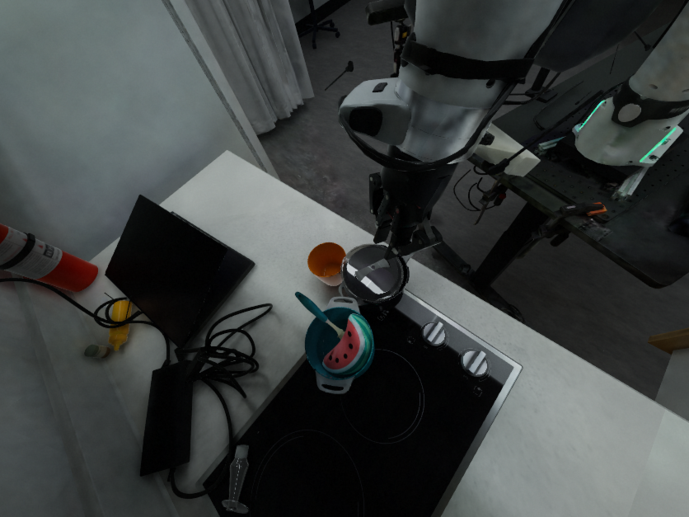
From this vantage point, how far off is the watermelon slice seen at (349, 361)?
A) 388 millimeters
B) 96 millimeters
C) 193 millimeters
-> A)
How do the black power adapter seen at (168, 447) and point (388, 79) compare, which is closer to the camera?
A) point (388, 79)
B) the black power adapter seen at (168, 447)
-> A)
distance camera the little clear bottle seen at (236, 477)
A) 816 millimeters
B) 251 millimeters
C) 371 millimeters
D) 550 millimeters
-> C)
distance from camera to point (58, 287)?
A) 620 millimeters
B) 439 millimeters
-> A)
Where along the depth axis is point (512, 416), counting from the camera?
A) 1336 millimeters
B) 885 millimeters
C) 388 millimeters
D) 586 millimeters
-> C)
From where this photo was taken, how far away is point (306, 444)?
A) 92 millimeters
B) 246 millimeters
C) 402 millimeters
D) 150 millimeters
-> C)
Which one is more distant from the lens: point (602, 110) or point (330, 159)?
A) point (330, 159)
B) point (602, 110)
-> A)
